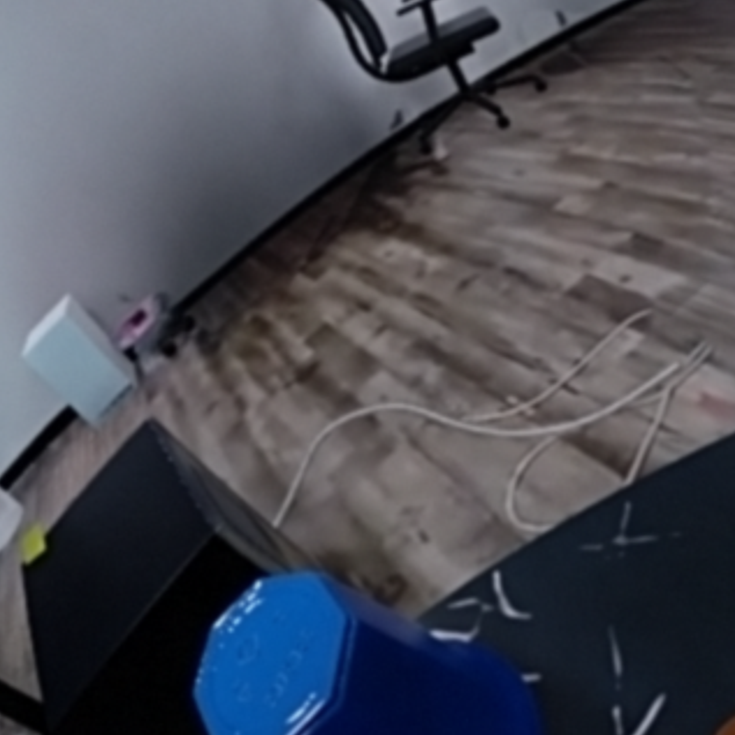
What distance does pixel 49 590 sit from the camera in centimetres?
90.3

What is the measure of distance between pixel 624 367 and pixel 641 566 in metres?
1.136

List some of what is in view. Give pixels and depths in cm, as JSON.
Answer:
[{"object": "blue plastic cup", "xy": [455, 726], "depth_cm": 13.9}]

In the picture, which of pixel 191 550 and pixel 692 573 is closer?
pixel 692 573

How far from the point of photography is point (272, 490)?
1605mm

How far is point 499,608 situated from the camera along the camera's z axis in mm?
198

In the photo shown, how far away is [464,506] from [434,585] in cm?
17.1

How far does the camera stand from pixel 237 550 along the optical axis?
0.781 meters

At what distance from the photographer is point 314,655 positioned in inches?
5.04

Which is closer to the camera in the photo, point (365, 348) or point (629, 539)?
point (629, 539)

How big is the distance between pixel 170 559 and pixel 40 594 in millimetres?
338

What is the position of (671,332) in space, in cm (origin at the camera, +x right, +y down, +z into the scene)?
(61.9, -8.2, 122.3)

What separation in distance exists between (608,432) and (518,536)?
10.34 inches

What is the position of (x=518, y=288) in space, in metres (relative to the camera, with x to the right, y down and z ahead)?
(0.385, -0.208, 1.638)

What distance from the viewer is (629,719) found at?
0.480 ft

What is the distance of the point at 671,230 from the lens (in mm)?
1474

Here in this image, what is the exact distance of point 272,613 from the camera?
0.473 feet
